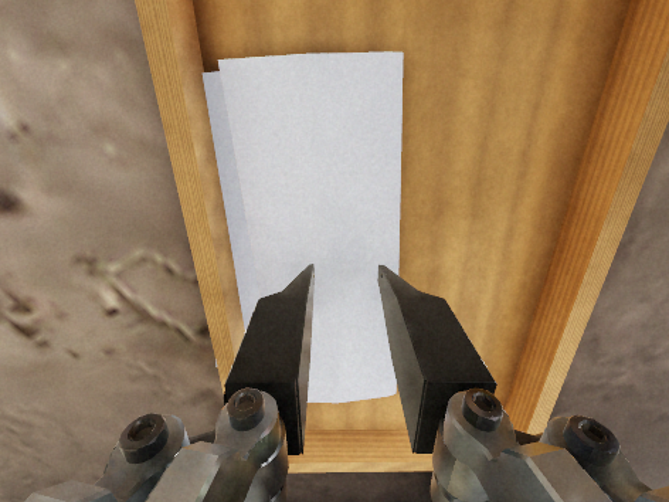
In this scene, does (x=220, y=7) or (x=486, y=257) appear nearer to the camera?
(x=220, y=7)

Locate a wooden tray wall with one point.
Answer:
(621, 124)

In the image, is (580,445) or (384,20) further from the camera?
(384,20)

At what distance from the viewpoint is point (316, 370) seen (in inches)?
5.45

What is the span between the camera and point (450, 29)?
8.8 cm

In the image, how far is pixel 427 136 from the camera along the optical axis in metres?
0.10

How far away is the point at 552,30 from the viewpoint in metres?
0.09

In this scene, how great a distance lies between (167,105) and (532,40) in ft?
0.38

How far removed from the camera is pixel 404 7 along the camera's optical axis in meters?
0.09

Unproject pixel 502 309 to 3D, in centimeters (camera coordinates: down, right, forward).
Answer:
(2.7, 7.7, 13.1)

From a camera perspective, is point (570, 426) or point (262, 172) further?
point (262, 172)

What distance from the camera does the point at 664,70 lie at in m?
0.08

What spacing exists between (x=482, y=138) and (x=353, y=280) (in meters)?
0.07

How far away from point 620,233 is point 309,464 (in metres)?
0.17

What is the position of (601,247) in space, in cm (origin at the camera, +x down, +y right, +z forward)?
(-0.1, 9.4, 10.0)

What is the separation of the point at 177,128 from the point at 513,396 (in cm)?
19.0

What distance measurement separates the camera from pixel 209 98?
0.09 metres

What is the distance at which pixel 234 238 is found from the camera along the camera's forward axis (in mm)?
115
